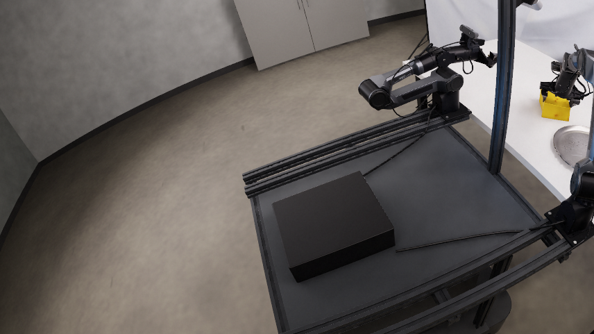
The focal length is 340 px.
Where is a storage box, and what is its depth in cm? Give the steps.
Pixel: (341, 205)
Endpoints: (281, 244), (381, 206)
Size in pixels = sqrt((381 - 281)^2 + (244 - 206)^2) = 107 px
Physical size: about 25.9 cm
Depth = focal length * physical size / size in pixels = 340 * 25.9 / 107 = 82.3 cm
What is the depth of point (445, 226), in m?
0.82
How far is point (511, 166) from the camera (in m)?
1.86
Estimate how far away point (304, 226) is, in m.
0.83
